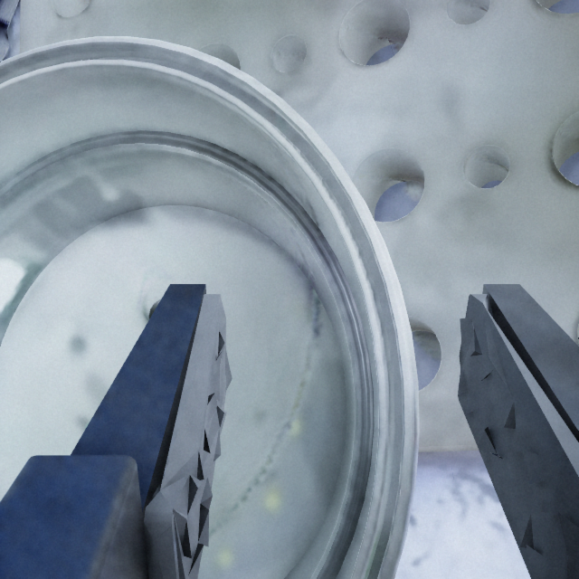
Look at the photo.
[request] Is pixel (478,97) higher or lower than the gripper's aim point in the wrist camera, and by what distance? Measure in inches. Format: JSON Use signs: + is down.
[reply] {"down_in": -0.2}
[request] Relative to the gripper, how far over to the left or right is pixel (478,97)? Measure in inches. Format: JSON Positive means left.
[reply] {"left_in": -2.3}
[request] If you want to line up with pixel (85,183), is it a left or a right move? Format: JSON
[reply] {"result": "left"}
